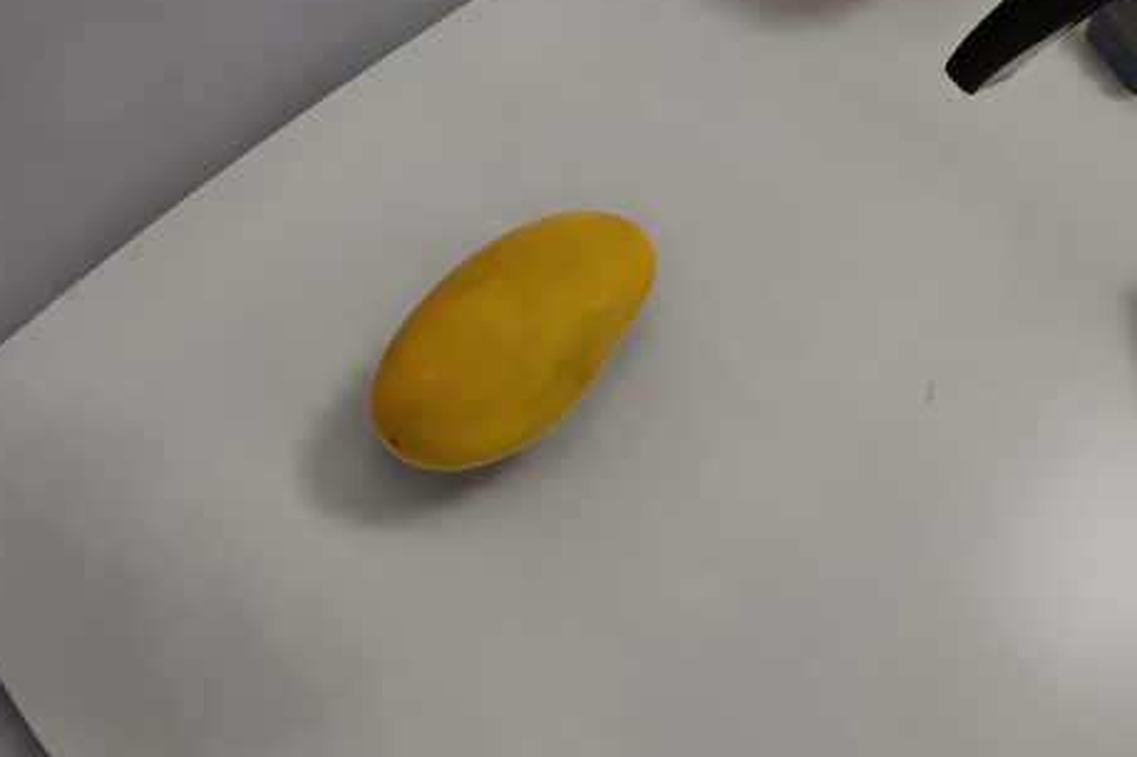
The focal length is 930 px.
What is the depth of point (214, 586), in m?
0.294
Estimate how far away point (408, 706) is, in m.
0.270
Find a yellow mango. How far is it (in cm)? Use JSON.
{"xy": [465, 395], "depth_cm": 27.3}
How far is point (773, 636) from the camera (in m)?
0.275
